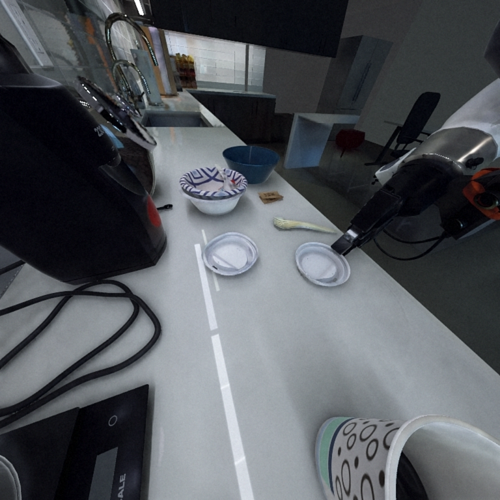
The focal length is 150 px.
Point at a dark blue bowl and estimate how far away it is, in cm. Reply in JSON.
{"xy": [260, 171], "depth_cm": 42.4}
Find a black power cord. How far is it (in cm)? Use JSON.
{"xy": [12, 308], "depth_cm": 17.1}
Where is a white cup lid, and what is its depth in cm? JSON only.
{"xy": [320, 263], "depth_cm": 28.1}
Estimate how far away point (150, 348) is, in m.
0.18
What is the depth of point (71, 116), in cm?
13.7
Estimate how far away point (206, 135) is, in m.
0.82
